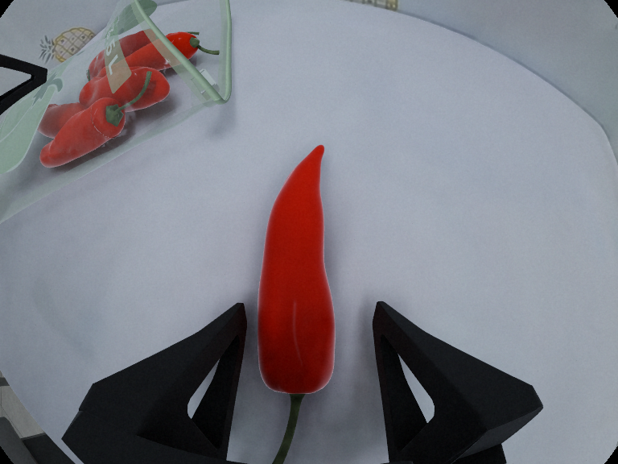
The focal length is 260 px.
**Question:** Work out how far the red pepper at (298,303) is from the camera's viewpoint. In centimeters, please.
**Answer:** Roughly 9.5 cm.

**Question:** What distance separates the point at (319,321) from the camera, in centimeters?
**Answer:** It's about 9.6 cm away.

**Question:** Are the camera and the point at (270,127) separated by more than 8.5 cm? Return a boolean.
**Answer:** True

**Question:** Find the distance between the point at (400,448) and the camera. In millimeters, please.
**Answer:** That's 65 mm.

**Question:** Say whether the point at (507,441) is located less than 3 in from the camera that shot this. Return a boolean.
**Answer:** False

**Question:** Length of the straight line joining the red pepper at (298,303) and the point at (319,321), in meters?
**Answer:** Close to 0.011 m.

